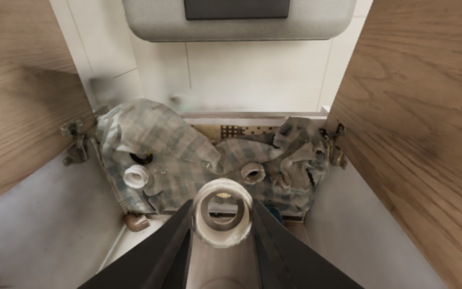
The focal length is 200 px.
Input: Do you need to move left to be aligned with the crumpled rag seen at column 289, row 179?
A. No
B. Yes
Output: A
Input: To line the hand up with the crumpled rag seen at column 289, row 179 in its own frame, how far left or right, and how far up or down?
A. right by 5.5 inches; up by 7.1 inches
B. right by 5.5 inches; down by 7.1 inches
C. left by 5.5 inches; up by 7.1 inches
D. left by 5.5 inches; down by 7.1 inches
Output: B
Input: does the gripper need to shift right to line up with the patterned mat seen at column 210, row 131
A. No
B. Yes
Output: A
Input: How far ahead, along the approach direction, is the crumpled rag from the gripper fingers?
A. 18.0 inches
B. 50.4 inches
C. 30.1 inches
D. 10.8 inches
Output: D
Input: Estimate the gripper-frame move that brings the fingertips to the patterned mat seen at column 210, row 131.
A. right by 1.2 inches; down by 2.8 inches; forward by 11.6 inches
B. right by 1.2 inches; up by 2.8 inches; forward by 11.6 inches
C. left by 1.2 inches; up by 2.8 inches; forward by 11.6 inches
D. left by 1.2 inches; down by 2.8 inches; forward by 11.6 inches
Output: D
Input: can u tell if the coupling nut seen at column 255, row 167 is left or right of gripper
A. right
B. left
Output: A
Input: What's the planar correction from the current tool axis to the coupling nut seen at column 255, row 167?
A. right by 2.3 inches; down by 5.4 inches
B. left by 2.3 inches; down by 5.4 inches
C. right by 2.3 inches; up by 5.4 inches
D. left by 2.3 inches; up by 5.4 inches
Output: A
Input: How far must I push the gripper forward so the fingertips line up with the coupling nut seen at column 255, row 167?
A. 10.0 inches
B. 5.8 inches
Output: A
